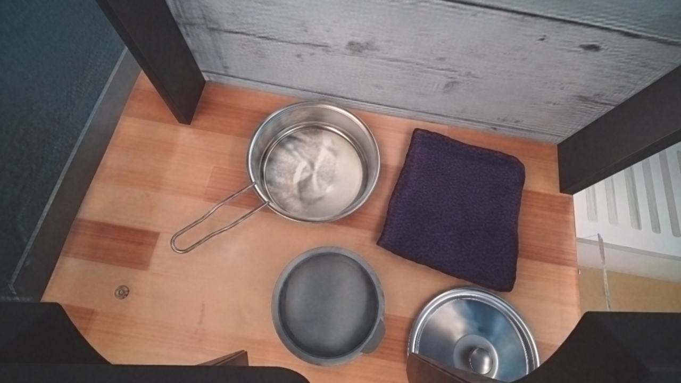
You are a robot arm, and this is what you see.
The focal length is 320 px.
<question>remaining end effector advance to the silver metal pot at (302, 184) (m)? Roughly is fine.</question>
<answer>approx. 0.14 m</answer>
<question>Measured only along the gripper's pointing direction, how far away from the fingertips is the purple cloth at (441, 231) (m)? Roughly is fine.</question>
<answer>approx. 0.11 m</answer>
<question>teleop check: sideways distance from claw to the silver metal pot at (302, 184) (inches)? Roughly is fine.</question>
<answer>1 in left</answer>
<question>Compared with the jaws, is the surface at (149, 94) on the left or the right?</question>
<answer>left</answer>
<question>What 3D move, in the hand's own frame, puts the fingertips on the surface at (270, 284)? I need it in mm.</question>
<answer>45 mm left, 25 mm down and 85 mm forward</answer>
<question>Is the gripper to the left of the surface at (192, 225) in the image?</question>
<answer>no</answer>
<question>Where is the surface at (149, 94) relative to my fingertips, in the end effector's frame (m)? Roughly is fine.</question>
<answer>0.16 m left, 0.10 m up and 0.18 m forward</answer>
